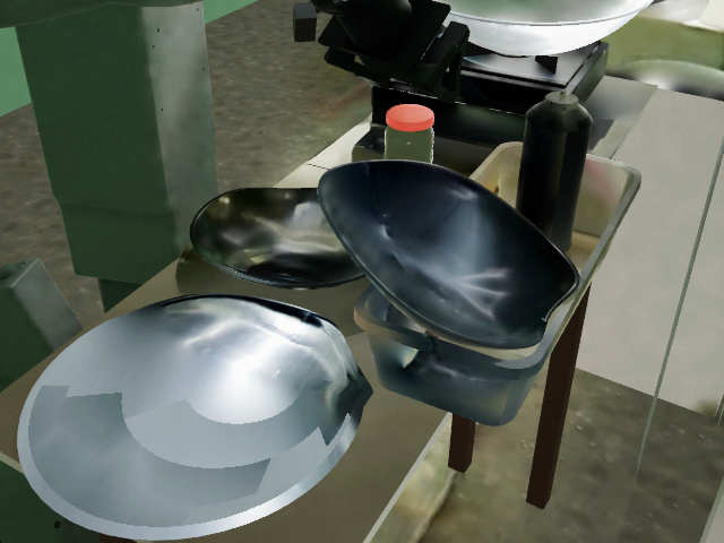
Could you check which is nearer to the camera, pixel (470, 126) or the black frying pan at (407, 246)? The black frying pan at (407, 246)
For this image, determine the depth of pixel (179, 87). ~104.1 cm
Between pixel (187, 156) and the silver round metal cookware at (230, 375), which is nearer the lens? The silver round metal cookware at (230, 375)
